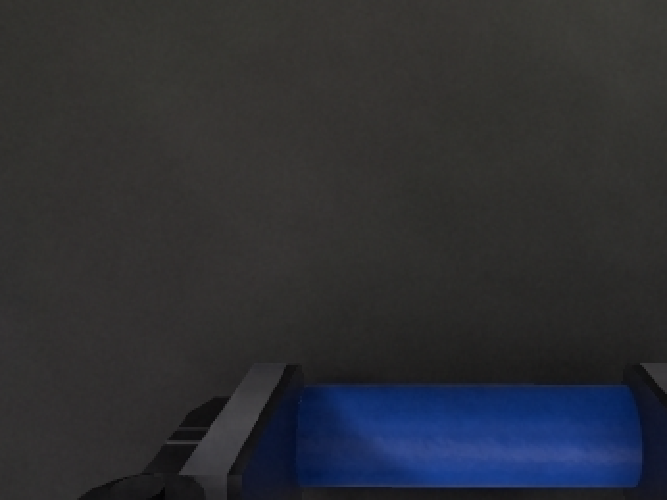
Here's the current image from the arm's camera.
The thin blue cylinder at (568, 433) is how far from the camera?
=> Maybe 10.3cm.
